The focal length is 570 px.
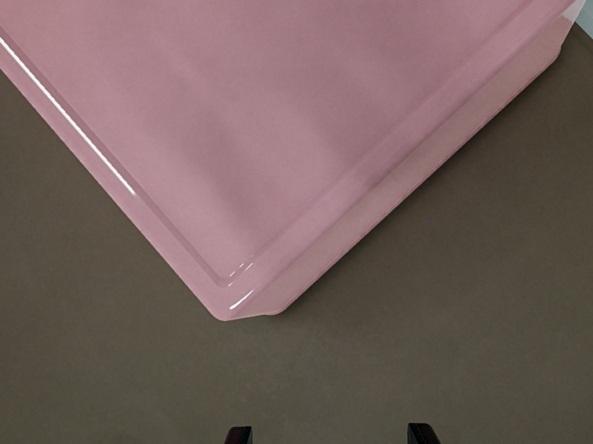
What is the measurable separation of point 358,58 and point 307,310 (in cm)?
16.4

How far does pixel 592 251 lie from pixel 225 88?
22.4 cm

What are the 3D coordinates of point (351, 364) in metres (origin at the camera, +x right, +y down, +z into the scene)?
(0.033, 0.085, 0.340)

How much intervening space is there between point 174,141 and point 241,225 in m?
0.048

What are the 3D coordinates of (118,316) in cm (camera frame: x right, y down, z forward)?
(-11.2, 6.0, 36.5)

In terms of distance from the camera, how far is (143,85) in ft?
0.836

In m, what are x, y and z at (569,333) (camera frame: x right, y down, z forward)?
(0.155, 0.063, 0.320)

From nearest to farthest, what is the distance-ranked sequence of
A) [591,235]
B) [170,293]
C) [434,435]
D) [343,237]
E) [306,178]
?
[434,435], [306,178], [343,237], [591,235], [170,293]

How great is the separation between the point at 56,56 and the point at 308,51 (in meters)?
0.118

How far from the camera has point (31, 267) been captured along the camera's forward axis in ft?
1.230

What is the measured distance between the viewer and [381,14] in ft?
0.780

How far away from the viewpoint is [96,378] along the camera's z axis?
0.367m

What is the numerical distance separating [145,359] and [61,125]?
0.542 ft

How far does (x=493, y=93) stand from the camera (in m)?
0.267

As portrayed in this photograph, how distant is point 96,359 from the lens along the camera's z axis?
36.7 centimetres

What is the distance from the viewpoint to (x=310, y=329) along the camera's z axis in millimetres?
345

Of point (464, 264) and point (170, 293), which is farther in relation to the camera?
point (170, 293)

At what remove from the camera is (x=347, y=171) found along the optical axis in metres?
0.239

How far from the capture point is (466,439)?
12.96 inches

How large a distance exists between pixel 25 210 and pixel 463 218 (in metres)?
0.279

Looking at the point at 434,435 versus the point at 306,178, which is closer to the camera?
the point at 434,435

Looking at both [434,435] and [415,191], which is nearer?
[434,435]

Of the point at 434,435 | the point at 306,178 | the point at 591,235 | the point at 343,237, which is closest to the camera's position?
the point at 434,435
